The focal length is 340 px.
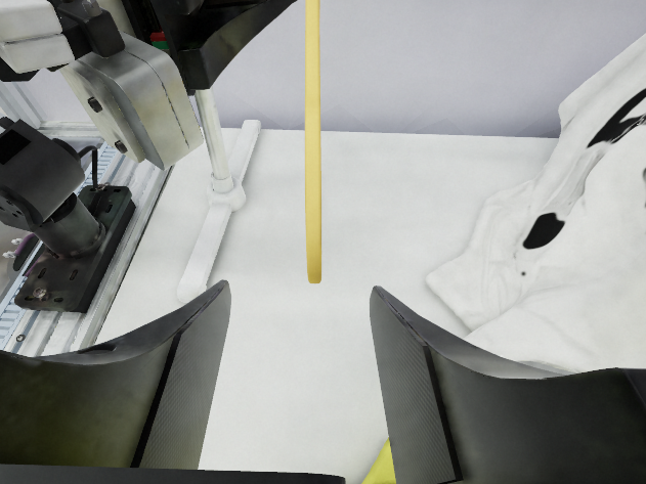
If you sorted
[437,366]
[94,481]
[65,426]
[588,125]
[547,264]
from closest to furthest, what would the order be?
[94,481], [65,426], [437,366], [547,264], [588,125]

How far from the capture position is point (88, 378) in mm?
51

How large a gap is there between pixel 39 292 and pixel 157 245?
0.471ft

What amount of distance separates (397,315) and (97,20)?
141 mm

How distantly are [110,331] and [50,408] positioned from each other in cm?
41.3

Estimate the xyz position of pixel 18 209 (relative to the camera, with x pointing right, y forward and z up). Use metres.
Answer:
(-0.295, 0.322, 0.027)

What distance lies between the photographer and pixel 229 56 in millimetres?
205

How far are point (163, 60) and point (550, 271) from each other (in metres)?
0.43

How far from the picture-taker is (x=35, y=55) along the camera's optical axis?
11.5 cm

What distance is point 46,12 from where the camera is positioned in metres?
0.11

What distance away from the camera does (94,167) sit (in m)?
0.45

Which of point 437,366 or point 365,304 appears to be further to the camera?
point 365,304

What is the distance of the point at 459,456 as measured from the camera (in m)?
0.07

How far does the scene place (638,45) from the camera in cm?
44.6

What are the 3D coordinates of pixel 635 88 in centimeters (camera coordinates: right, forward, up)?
(34.6, 42.8, 16.3)

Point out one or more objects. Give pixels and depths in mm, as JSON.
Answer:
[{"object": "clothes rack", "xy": [197, 276], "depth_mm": 415}, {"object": "yellow hanger", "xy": [313, 103], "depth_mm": 134}]

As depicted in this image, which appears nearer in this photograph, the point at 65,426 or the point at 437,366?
the point at 65,426

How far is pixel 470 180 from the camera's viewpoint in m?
0.56
